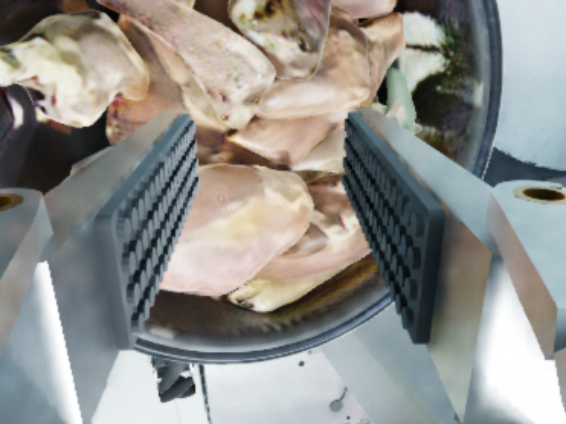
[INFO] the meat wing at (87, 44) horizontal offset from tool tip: Left by 8cm
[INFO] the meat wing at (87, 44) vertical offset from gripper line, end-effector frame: Up by 2cm
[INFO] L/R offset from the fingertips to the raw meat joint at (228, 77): Left by 2cm
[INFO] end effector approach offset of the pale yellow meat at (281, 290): 16cm
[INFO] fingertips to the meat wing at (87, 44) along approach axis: 13cm
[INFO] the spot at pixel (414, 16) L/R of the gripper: Right
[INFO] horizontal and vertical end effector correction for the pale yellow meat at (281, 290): Right by 1cm, then down by 13cm
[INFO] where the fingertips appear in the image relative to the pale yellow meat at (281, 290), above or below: Above
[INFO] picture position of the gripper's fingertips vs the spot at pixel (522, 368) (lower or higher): Higher
